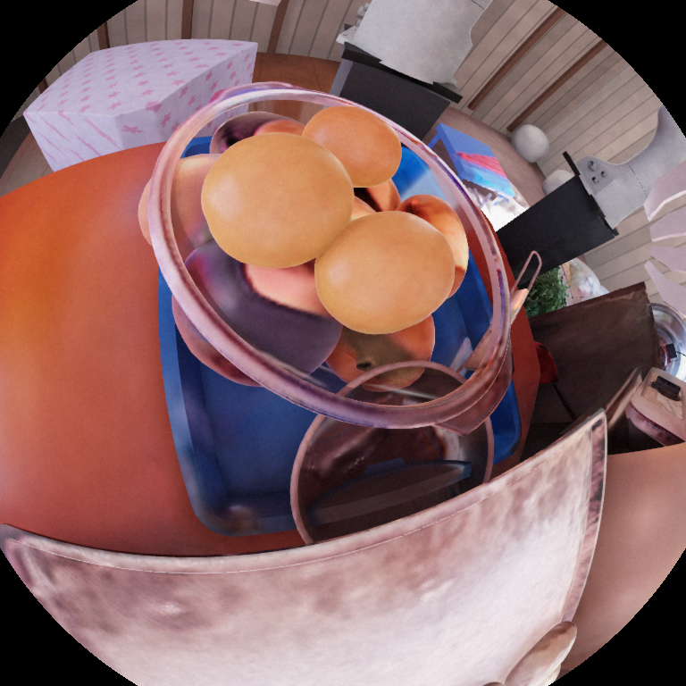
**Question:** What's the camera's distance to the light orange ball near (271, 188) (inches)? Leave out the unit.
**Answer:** 3.8

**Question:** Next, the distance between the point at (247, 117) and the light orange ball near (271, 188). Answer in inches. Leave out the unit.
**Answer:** 5.6

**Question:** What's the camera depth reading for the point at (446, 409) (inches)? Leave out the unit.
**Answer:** 5.2

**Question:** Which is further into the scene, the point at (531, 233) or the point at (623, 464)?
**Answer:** point at (531, 233)

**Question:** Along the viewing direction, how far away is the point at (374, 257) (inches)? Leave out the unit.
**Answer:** 4.6

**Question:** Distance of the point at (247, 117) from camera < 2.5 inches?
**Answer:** no

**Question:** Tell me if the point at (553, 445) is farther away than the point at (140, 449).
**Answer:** no

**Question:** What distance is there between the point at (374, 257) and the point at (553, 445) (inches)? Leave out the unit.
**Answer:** 5.1

